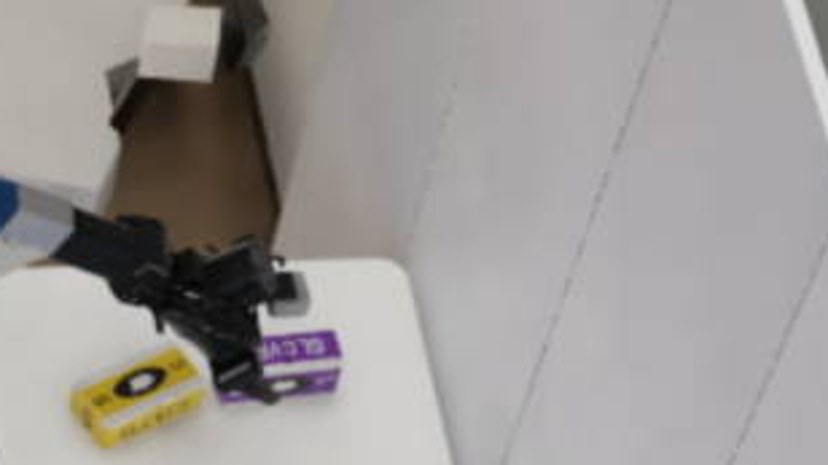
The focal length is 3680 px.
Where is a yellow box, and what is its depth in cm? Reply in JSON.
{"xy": [146, 385], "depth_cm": 392.7}
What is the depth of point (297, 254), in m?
4.645
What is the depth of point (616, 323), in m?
3.436
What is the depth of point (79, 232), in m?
3.565
